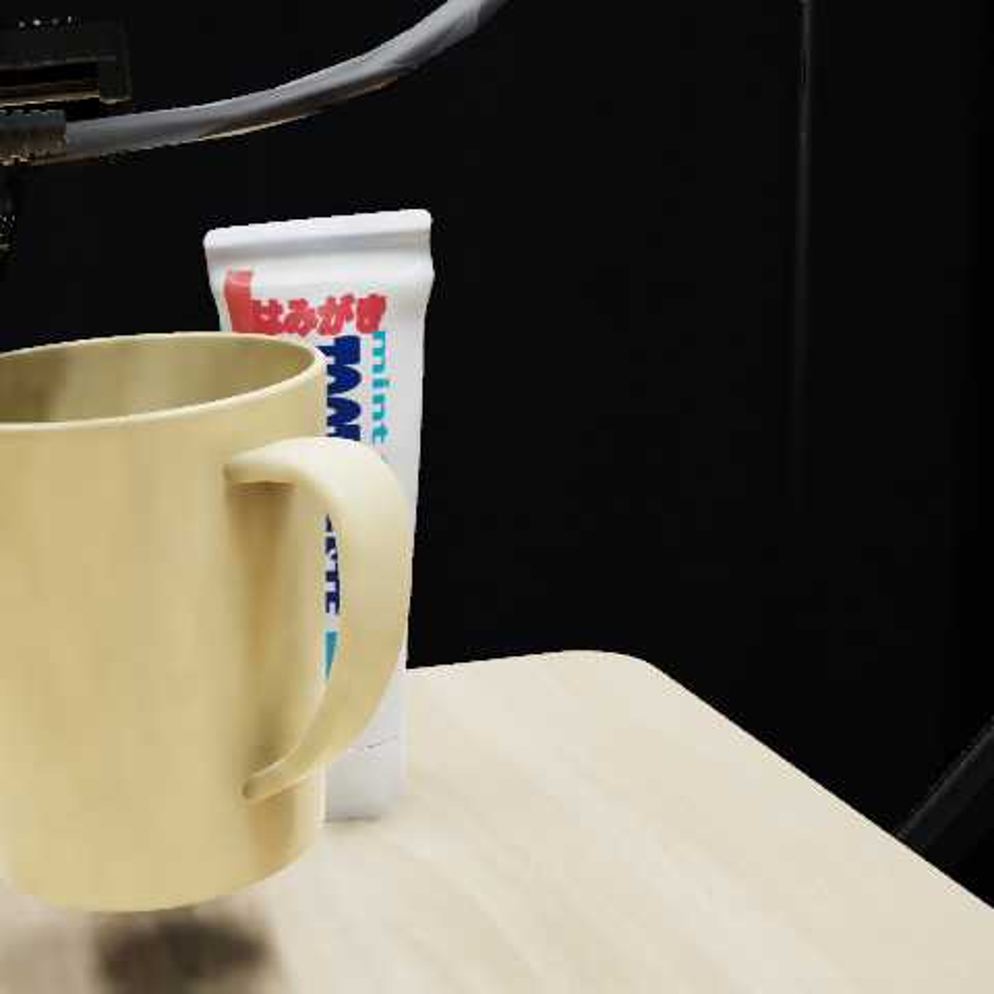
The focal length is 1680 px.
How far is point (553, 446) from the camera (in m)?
1.386
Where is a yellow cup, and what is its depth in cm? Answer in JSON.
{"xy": [69, 516], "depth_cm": 29.8}
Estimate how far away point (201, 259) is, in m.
1.286
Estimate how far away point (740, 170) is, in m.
1.333
